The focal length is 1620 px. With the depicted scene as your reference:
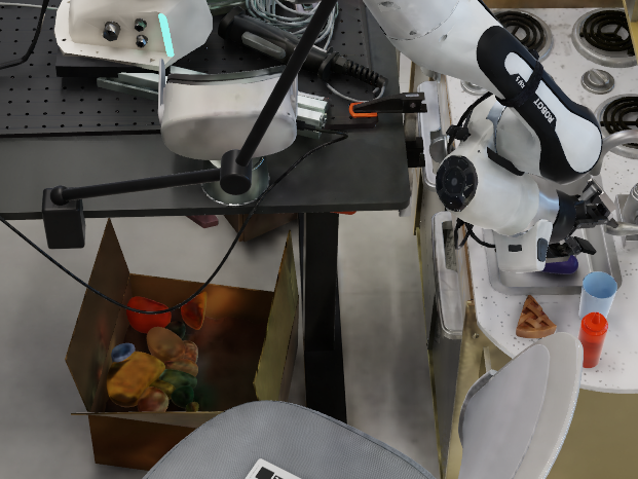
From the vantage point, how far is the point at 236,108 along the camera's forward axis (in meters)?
2.069

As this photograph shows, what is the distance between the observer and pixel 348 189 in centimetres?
220.6

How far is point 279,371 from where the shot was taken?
266.3 centimetres

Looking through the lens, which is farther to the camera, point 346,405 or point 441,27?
point 346,405

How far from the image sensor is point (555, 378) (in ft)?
5.855

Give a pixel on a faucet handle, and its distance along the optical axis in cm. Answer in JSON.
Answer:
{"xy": [625, 228], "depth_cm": 228.9}

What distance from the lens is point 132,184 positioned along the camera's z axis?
80.26 inches

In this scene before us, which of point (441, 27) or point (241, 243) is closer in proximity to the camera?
point (441, 27)

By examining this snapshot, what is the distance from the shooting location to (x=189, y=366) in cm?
273.2

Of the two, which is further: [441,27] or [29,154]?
[29,154]

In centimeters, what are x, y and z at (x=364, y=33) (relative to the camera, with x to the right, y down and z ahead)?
(6.7, -30.3, 239.4)

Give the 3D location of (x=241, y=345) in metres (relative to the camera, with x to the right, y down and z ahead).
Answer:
(-0.134, 0.185, 2.814)

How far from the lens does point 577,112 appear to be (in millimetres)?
1991

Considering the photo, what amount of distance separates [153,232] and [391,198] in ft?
3.204

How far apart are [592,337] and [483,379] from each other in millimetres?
218

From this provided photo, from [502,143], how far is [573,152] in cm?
9.8

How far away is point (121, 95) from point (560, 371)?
2.721 ft

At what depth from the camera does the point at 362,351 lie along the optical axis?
2907 millimetres
